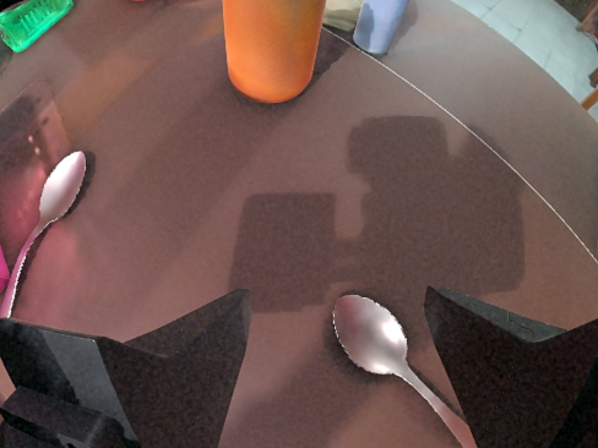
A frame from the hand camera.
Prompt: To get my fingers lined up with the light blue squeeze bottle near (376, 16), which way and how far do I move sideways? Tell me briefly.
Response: Roughly 59 mm to the right.

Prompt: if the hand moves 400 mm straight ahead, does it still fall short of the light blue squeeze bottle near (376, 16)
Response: No

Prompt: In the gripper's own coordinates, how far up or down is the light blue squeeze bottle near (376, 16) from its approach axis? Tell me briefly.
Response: It's 190 mm up.

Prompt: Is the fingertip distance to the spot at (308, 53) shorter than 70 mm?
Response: No

